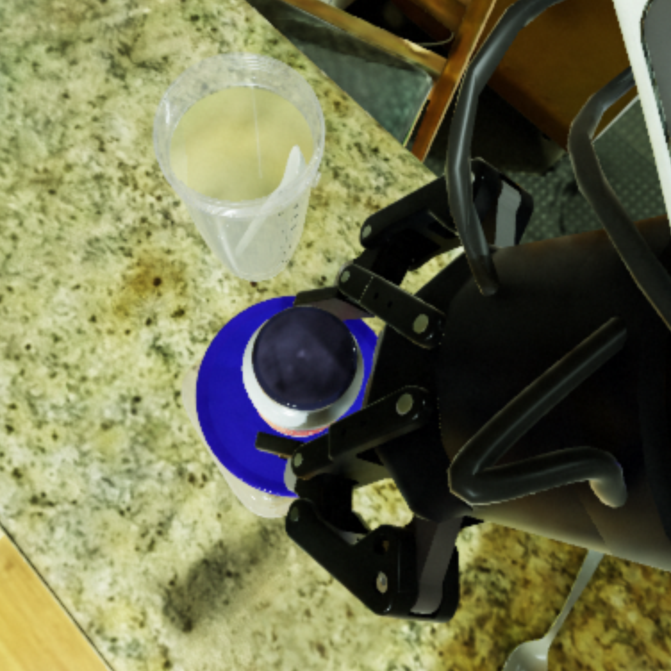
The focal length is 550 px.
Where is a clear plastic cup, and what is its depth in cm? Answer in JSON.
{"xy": [256, 125], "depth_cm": 40.2}
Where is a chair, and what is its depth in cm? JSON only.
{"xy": [313, 24], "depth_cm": 95.5}
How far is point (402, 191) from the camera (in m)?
0.520
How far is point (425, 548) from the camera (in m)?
0.154
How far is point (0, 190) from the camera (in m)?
0.527
